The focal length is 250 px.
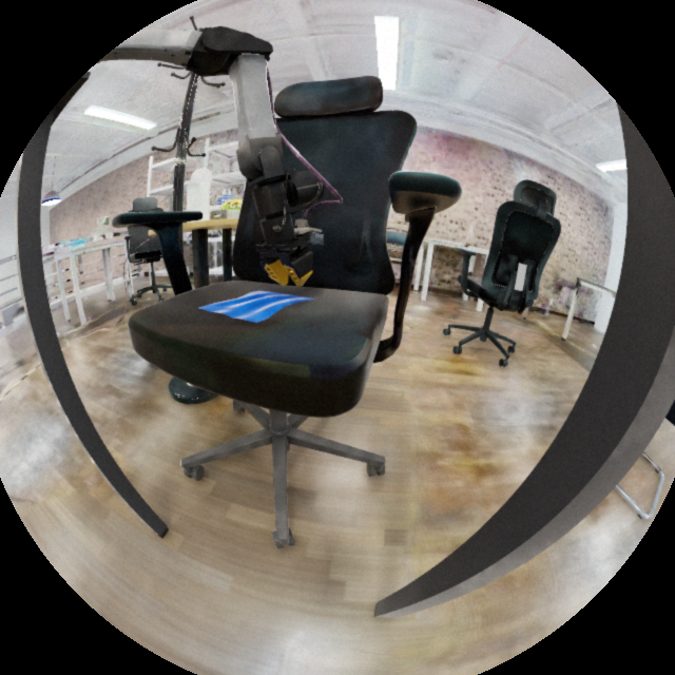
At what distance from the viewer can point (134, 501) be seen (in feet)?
1.164

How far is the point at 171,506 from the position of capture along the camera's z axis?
1.706 ft

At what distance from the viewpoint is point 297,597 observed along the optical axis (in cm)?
35.9

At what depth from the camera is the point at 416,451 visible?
2.769 ft

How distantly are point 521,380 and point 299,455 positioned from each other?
1.452 metres

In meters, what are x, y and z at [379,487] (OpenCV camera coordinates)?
(0.133, 0.480, 0.698)

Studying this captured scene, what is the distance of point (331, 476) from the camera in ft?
2.413

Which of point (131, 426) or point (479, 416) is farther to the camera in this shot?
point (479, 416)

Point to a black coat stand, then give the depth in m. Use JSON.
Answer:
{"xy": [187, 118], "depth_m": 0.586}

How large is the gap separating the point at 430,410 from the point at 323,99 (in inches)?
51.55

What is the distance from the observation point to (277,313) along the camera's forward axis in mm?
434

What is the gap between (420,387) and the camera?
4.095ft

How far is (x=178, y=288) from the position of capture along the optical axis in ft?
1.852

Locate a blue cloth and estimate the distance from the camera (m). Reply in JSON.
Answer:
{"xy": [253, 306], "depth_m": 0.464}

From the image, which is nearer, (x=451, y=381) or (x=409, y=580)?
(x=409, y=580)

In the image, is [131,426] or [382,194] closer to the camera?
[382,194]

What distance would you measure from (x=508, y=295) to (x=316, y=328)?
57.25 inches

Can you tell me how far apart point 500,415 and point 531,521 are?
1191 mm

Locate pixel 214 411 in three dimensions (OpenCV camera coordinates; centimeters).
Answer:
(-52.5, 31.8, 95.6)

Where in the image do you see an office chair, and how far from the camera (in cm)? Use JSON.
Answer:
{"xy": [525, 227], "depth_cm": 109.9}
